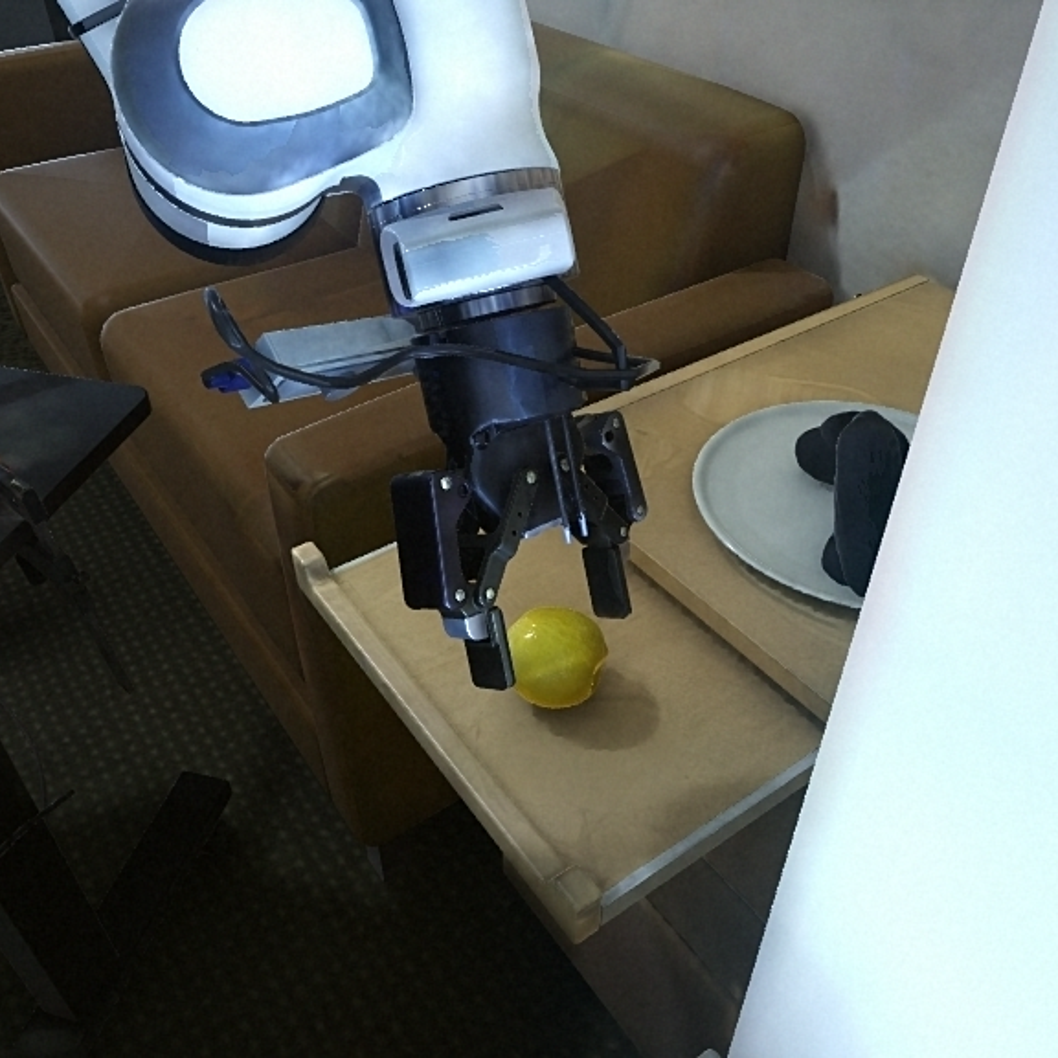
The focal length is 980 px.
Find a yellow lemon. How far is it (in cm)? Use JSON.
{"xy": [539, 651], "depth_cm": 63.7}
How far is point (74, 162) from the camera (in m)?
2.047
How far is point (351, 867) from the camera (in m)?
1.360
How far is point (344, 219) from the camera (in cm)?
175.3
